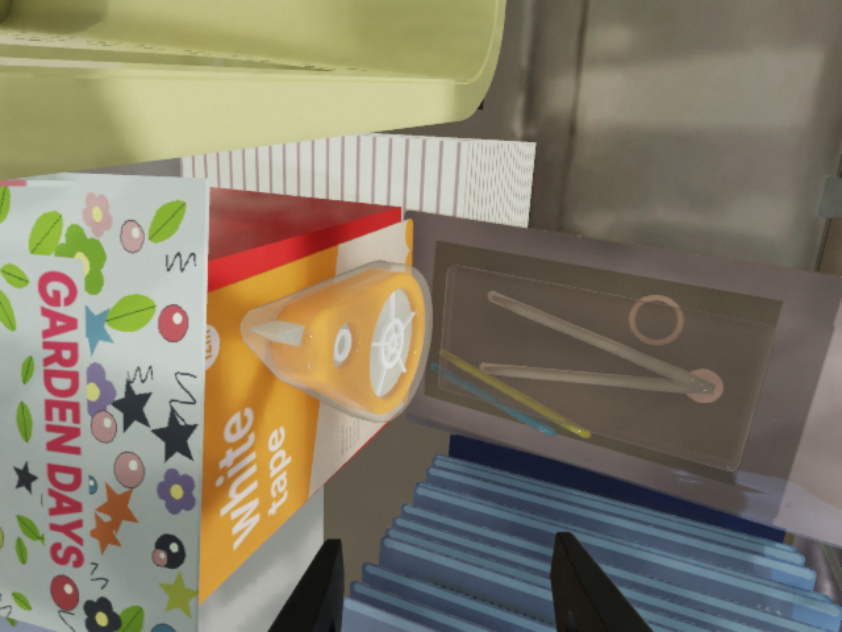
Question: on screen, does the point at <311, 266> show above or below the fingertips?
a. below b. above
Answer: b

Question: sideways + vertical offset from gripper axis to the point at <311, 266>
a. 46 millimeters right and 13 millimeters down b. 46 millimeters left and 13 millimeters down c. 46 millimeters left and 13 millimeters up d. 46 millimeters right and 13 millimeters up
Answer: c

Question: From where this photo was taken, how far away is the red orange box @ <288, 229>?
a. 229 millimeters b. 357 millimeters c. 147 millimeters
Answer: a

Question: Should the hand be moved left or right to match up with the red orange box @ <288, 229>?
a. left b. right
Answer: a

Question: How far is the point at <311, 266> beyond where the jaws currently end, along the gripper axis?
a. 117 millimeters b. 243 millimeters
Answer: a

